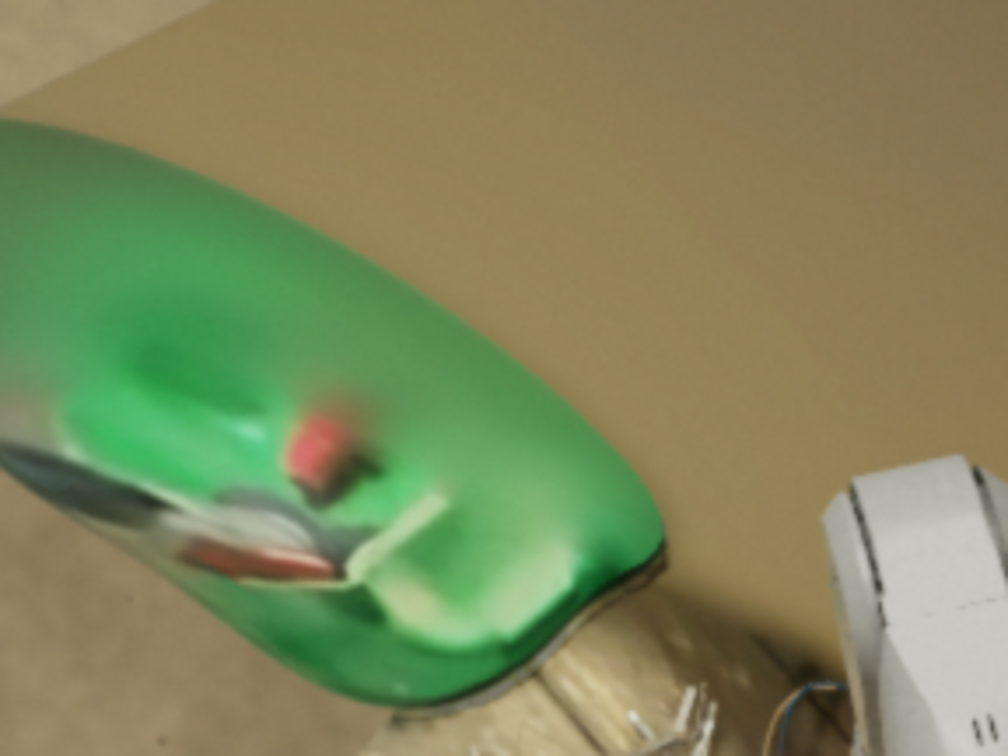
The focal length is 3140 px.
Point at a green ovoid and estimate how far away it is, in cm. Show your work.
Location: (155, 344)
Edge pixels: (133, 559), (350, 248)
Size in pixels = √((350 - 133)² + (559 - 248)²) = 379 px
Actual size ≈ 27.4 cm
Distance from the camera = focal length × actual size / size in pixels = 3140 × 27.4 / 379 = 227.0 cm
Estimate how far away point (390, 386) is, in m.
2.174
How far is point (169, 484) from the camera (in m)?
2.118
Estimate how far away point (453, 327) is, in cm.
225.0
